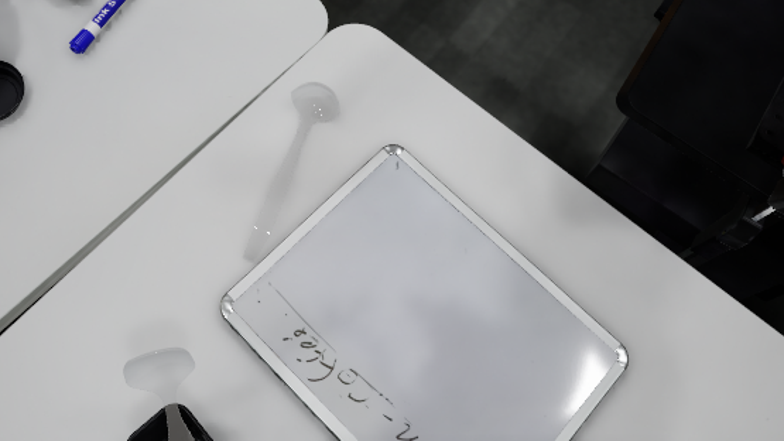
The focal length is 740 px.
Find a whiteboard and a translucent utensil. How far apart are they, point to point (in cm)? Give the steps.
Whiteboard: pixel (400, 356), depth ≈ 76.7 cm
Translucent utensil: pixel (158, 376), depth ≈ 62.9 cm
Difference in the image plane ≈ 21.5 cm
Depth difference = 76.7 − 62.9 = 13.8 cm
Total distance = √(difference in the image plane² + depth difference²) = √(21.5² + 13.8²) = 25.5 cm
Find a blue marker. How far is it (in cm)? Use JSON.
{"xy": [113, 3], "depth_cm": 91.3}
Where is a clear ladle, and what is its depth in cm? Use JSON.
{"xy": [308, 103], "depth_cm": 89.0}
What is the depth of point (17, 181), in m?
0.82
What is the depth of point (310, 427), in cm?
74.3
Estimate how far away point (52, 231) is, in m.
0.80
